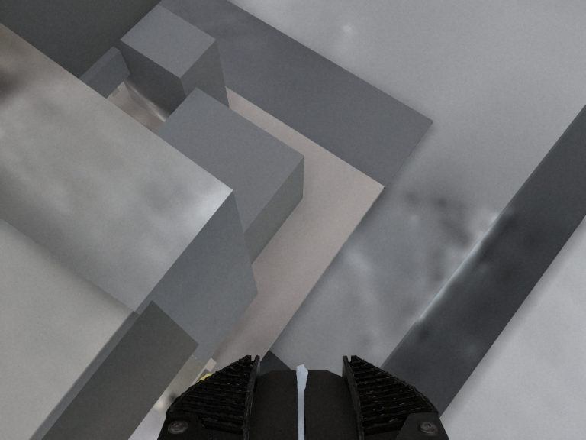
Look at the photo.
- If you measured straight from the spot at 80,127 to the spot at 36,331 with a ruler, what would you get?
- It's about 6.8 centimetres.
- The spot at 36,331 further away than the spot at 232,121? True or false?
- false
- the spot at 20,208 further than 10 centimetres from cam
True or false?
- true
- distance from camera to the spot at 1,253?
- Roughly 17.5 centimetres.
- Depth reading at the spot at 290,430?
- 15.4 centimetres.
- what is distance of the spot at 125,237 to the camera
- Approximately 17.1 centimetres.
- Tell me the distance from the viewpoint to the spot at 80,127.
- It's 18.5 centimetres away.
